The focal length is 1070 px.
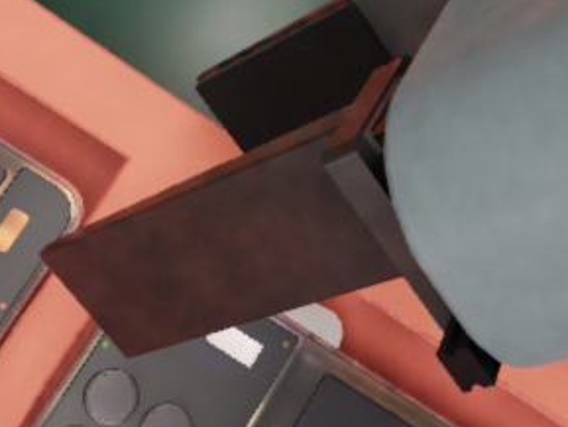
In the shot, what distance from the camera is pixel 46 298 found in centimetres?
30.0

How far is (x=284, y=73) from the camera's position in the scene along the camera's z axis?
26.0 centimetres

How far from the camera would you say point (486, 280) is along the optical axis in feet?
0.426

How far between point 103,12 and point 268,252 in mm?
196

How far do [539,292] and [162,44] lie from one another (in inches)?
10.17

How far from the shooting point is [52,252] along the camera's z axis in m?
0.220

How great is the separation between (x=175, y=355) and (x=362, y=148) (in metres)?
0.172

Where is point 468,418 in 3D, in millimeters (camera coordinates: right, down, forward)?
(56, 62, 324)

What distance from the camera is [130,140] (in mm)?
306

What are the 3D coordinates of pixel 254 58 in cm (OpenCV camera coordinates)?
(-0.7, -3.8, 26.1)

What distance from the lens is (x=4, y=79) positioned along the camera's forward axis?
1.042 ft

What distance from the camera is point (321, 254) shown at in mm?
188

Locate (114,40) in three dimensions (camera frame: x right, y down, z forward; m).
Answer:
(-0.057, -0.059, 0.364)

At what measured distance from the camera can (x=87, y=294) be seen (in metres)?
0.223

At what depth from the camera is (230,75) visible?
26.7 centimetres
